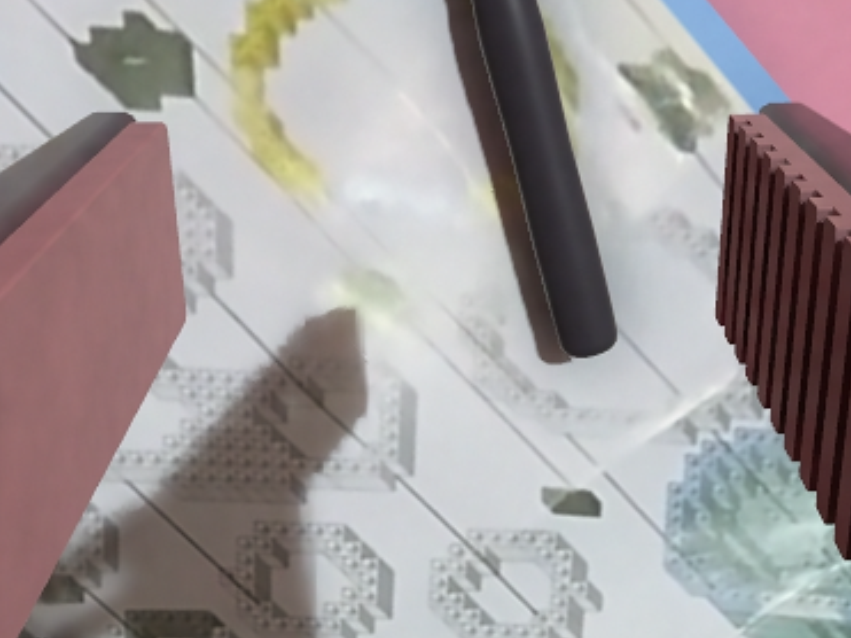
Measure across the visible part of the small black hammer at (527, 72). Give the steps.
Actual size ≈ 1.0 cm
Edges: (491, 82), (554, 66)
Apparent size = √((554 − 491)² + (82 − 66)²) = 65 px
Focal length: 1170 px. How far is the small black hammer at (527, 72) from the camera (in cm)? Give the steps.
Distance = focal length × actual size ÷ apparent size = 1170 × 1.0 ÷ 65 = 18.0 cm
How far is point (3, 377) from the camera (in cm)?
6.6
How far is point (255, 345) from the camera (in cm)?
20.6
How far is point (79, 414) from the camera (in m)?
0.079
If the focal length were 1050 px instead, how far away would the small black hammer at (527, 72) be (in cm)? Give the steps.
Distance = focal length × actual size ÷ apparent size = 1050 × 1.0 ÷ 65 = 16.2 cm
